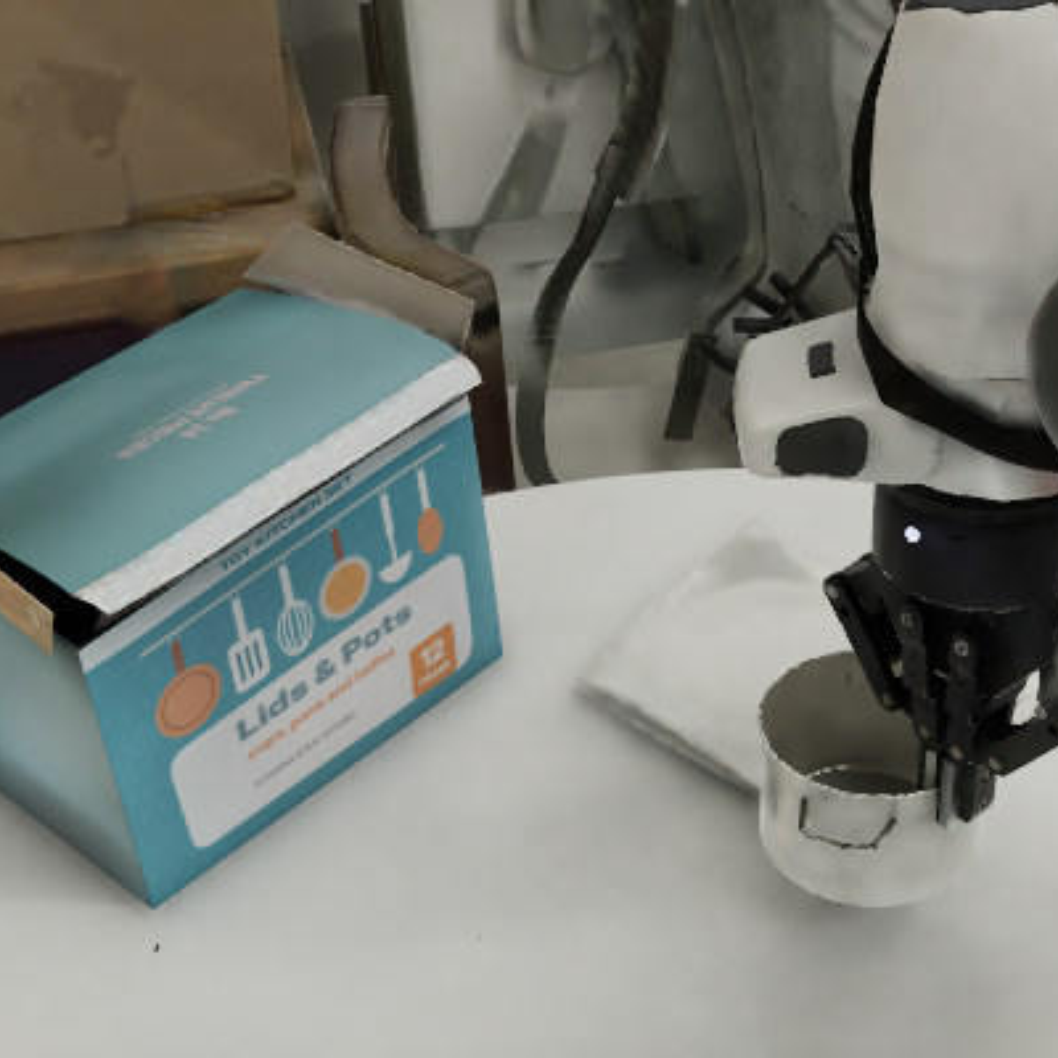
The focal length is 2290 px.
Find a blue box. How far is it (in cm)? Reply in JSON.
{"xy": [51, 562], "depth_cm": 92.5}
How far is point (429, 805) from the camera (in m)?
1.057
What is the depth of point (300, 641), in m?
1.019
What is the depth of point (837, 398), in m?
0.778
